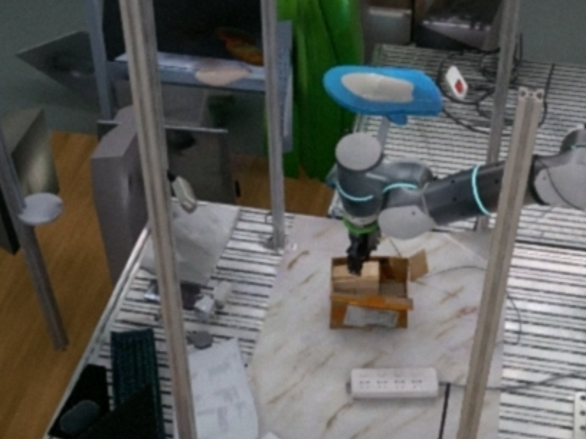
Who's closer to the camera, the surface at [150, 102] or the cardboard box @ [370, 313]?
The surface at [150, 102].
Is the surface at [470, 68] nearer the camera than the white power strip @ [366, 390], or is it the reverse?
The white power strip @ [366, 390].
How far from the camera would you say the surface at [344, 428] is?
About 2.48 metres.
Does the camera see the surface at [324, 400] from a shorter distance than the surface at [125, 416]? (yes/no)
No.
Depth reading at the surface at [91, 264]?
About 3.99 metres.
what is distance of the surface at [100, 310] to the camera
About 3.82 metres.
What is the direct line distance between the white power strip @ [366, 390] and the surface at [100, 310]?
About 1.55 metres.
